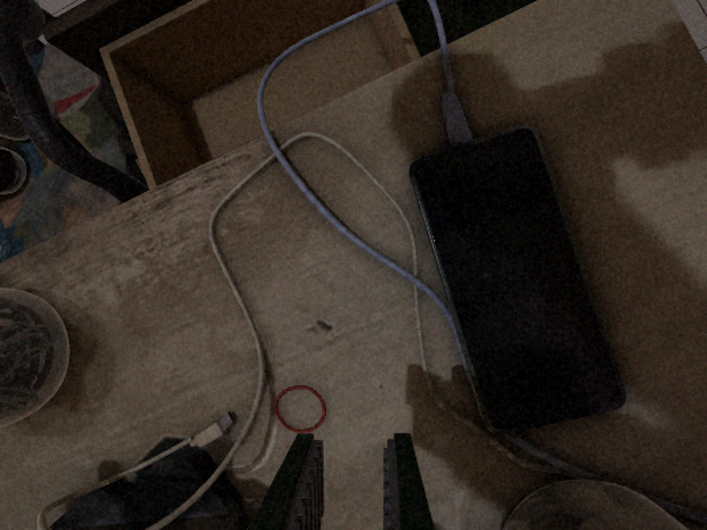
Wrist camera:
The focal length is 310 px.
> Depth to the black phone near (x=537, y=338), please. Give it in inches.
Estimated at 6 inches.
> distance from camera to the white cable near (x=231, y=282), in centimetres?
Estimated at 21 centimetres.
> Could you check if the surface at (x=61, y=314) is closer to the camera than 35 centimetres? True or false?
True.
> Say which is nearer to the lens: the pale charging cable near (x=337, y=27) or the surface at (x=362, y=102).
I'd say the surface at (x=362, y=102).
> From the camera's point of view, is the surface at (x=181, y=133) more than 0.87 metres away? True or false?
False.
